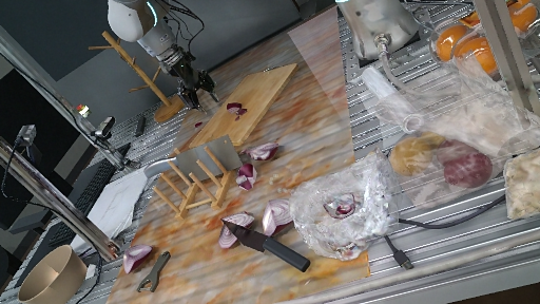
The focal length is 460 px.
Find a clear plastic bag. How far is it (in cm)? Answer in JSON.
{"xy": [370, 183], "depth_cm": 67.0}
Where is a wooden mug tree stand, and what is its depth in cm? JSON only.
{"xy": [169, 107], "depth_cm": 172.1}
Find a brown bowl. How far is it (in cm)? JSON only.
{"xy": [46, 279], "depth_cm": 118.9}
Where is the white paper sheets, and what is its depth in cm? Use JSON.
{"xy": [109, 211], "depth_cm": 131.9}
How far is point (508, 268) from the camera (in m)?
0.54
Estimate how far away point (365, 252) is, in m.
0.68
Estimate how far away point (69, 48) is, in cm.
182.8
